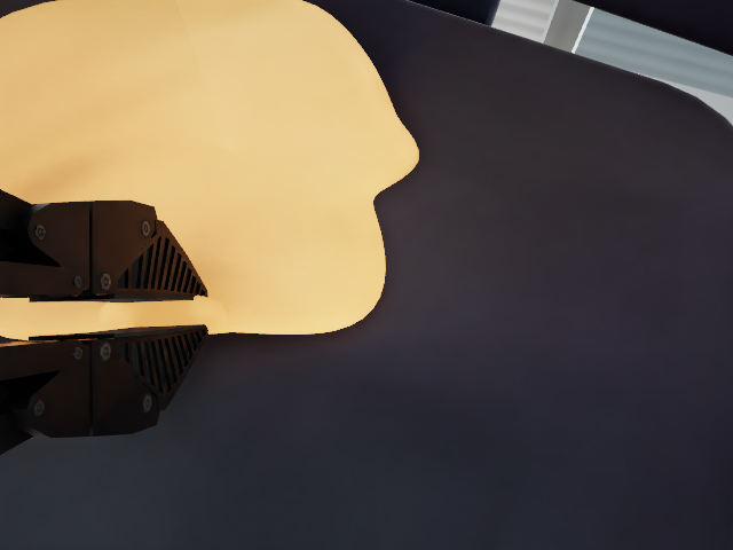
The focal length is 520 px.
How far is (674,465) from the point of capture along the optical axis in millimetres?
189

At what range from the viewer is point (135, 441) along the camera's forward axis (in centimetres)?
19.7

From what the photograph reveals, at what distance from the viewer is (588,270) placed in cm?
22.7

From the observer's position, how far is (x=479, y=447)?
0.194m

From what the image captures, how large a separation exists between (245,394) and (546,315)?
0.128 meters

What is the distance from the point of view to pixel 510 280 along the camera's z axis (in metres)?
0.226

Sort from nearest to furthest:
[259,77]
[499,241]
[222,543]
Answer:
[222,543] < [499,241] < [259,77]

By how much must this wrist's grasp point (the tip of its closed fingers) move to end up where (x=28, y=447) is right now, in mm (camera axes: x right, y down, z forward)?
(-52, 50, -7)

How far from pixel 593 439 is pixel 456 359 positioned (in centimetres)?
5.8

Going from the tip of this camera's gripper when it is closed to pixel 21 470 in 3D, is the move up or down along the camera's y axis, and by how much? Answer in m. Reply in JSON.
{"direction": "down", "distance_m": 0.057}

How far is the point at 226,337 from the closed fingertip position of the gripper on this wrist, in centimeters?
2.4

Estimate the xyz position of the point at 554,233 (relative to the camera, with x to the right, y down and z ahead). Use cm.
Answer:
(8.6, -1.9, 23.6)

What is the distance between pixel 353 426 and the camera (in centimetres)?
19.8

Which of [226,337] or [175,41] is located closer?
[226,337]

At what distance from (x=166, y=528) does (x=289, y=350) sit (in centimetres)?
7.7

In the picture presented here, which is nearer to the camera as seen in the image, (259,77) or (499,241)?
(499,241)

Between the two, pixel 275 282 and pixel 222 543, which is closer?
pixel 222 543

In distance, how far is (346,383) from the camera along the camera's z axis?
20.6 cm

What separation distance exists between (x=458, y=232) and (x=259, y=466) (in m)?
0.131

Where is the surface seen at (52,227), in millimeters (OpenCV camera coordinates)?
(-71, -11, 117)

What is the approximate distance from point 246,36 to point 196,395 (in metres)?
0.185

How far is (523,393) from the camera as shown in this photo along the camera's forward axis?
0.666ft

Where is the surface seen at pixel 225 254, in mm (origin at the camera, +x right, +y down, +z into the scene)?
(-61, -9, 223)

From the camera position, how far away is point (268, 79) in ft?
0.849

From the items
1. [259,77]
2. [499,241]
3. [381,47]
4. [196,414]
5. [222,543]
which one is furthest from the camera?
[381,47]

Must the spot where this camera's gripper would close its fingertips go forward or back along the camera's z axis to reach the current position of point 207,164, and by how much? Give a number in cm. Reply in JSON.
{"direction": "forward", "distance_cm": 3.4}

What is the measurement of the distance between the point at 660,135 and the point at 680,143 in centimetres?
1.0
